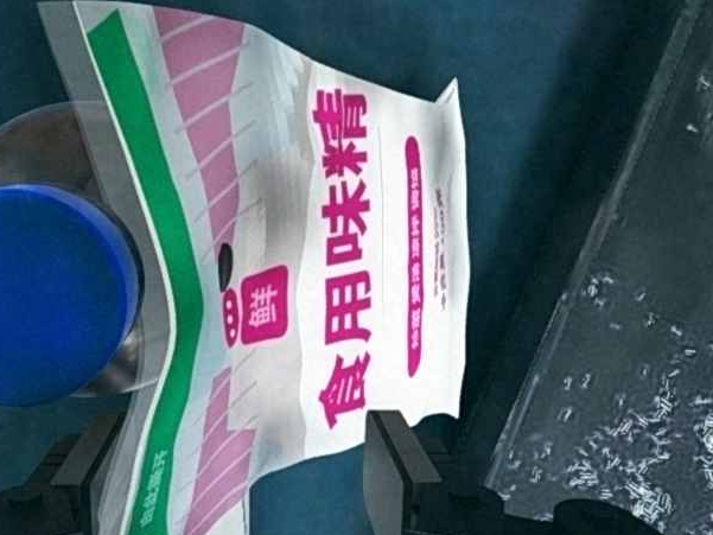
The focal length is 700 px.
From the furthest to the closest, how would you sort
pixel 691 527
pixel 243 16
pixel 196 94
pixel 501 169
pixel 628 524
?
pixel 691 527
pixel 501 169
pixel 243 16
pixel 196 94
pixel 628 524

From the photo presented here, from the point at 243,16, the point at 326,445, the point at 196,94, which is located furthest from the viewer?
the point at 243,16

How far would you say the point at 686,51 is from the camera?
0.251 meters

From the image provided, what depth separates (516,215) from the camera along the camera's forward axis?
25.8 cm

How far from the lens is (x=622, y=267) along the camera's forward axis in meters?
0.261

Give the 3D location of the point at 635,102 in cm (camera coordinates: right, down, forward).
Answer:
(8.7, -5.2, 23.1)

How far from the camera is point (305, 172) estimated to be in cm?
15.0

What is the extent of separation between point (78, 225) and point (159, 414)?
4.3cm

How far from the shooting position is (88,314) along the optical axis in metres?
0.090

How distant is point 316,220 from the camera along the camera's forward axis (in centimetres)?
15.5

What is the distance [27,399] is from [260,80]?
78 millimetres

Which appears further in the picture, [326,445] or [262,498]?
[262,498]

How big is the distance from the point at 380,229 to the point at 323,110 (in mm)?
34

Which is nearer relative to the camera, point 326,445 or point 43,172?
point 43,172

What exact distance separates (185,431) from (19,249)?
5.2 cm

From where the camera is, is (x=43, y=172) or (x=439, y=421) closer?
(x=43, y=172)

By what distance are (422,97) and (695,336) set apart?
0.134 metres

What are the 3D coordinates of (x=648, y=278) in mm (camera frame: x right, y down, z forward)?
(104, 4, 263)

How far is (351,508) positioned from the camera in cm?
26.7

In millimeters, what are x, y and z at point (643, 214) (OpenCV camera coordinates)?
(100, -19, 259)

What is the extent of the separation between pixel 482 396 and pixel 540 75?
0.116 m

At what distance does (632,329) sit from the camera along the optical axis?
10.47 inches

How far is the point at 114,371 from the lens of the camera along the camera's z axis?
0.122 metres
